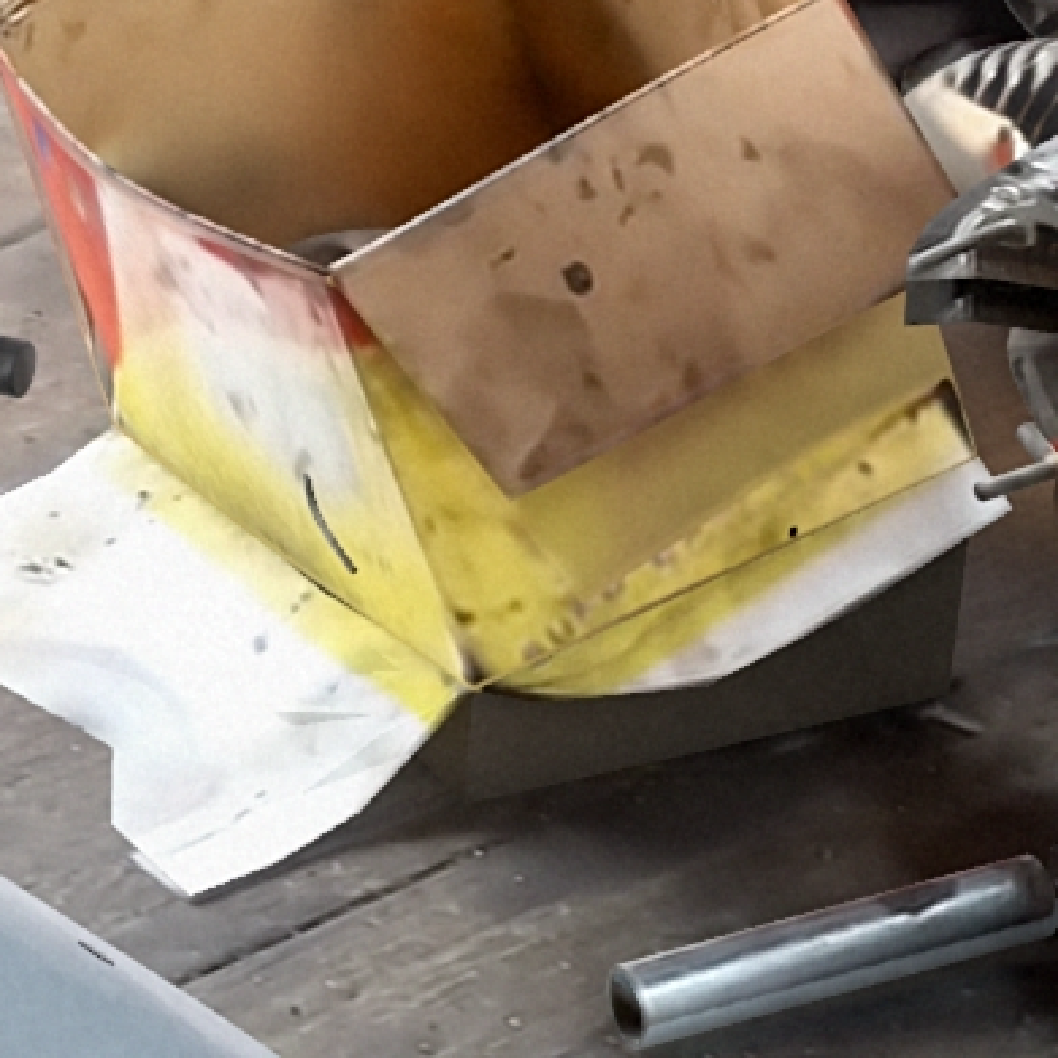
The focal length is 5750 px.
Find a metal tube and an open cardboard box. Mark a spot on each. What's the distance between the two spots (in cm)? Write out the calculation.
Metal tube: pixel (1016, 913), depth: about 168.9 cm
Open cardboard box: pixel (604, 133), depth: about 167.7 cm
Gap across the image: about 25.9 cm
Depth gap = 168.9 - 167.7 = 1.2 cm
Straight-line distance = sqrt(gap across the image^2 + depth gap^2) = sqrt(25.9^2 + 1.2^2) = 25.9 cm
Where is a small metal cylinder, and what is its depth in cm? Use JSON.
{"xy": [17, 369], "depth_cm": 164.1}
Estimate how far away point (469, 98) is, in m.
1.927
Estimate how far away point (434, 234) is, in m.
1.663
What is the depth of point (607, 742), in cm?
178.0
